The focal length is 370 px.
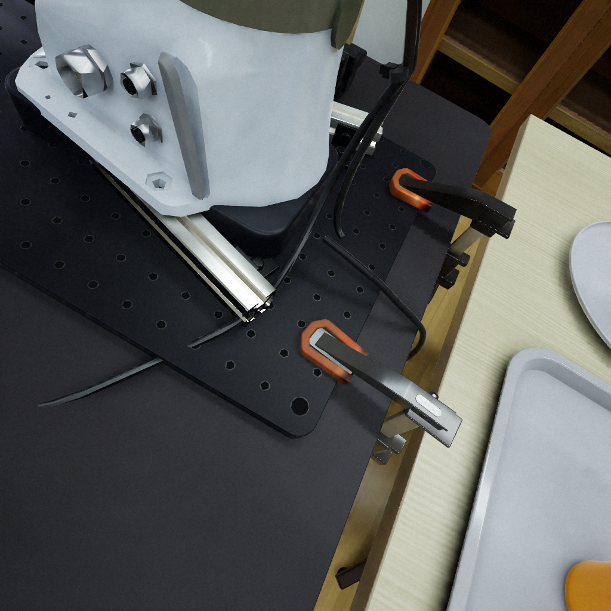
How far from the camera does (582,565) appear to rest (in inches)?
11.47

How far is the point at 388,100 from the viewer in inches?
7.19

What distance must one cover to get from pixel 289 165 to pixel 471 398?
0.28m

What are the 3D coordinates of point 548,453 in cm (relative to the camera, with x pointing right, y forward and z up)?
(22.6, 34.2, -13.8)

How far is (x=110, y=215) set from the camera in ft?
0.85

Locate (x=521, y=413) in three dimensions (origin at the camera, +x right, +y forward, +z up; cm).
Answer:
(21.0, 35.6, -10.4)

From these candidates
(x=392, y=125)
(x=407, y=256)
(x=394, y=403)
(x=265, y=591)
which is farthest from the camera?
(x=394, y=403)

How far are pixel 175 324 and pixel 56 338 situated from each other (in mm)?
71

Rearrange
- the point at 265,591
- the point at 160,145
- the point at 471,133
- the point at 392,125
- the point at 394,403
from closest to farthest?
the point at 265,591 → the point at 160,145 → the point at 392,125 → the point at 471,133 → the point at 394,403

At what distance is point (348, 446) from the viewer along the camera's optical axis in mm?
238

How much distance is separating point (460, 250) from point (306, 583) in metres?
0.31

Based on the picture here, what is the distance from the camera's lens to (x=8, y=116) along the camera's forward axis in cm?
27.8

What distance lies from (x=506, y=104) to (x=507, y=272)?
1077 millimetres

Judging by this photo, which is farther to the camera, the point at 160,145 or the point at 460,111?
the point at 460,111

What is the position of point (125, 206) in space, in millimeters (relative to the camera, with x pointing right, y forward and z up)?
(-131, 266, 71)

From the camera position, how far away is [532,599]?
0.924 feet

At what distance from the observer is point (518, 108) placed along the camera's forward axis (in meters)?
1.20

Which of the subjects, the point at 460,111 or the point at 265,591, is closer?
the point at 265,591

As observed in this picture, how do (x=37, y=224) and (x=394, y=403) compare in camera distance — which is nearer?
(x=37, y=224)

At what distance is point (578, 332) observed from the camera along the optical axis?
0.43 m

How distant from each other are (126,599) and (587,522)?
0.36 meters

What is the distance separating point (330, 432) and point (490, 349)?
236 mm

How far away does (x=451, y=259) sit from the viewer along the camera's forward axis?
376mm
